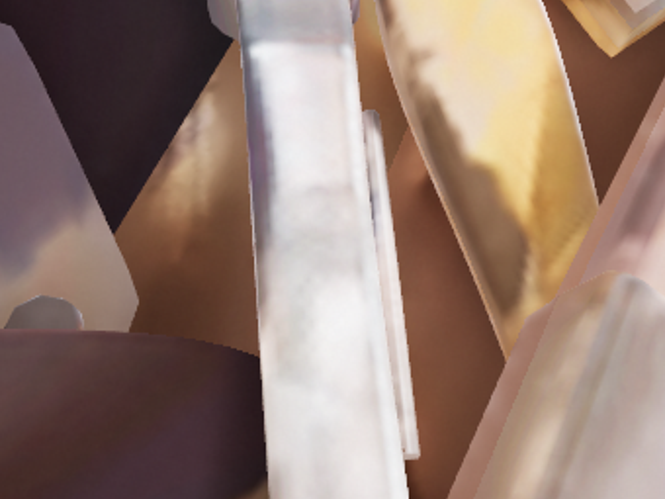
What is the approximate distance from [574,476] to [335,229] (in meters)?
0.042

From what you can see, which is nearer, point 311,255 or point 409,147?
point 311,255

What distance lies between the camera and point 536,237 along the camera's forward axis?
12.8 centimetres

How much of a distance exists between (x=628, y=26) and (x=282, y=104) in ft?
0.240

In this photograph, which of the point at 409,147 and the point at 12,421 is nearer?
the point at 12,421

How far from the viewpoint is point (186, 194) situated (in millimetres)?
160

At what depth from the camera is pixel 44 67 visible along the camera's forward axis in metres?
0.130

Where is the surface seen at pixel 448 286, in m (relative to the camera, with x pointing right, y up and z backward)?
(0.019, -0.006, -0.138)

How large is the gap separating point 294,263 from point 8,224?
38mm

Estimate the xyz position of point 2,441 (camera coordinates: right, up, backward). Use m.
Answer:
(-0.035, -0.020, -0.090)

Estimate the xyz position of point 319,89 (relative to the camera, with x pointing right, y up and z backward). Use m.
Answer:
(-0.002, 0.023, -0.126)

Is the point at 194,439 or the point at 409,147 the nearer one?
the point at 194,439

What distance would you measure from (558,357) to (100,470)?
0.050 meters

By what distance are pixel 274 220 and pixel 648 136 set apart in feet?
0.181

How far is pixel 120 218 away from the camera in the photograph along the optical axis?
0.516 ft

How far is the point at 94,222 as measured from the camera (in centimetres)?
12.7

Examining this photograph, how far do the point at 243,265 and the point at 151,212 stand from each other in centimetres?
2.1

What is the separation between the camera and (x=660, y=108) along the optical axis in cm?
12.3

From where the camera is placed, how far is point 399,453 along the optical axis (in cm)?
8.2

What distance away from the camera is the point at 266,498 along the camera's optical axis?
0.095 meters

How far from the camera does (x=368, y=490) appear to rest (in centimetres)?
7.8
